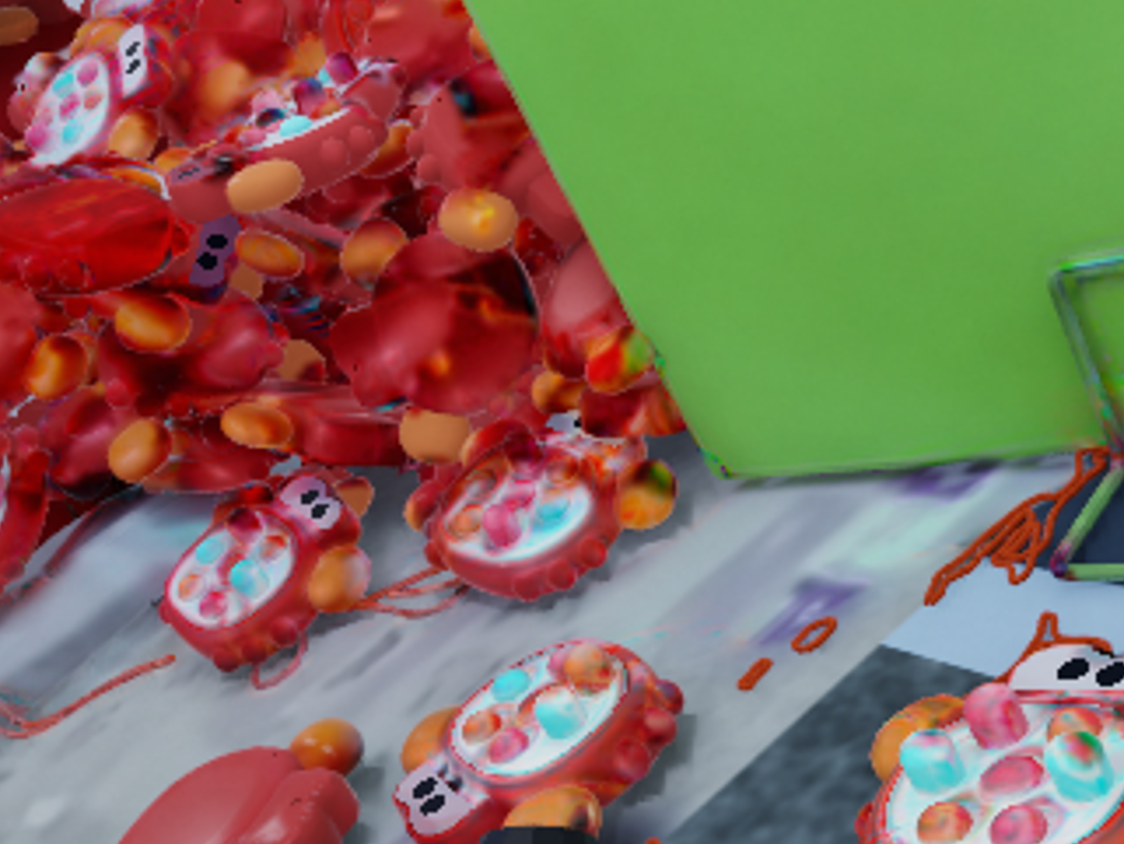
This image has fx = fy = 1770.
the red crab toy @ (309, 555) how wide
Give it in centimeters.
Around 9.5 cm.
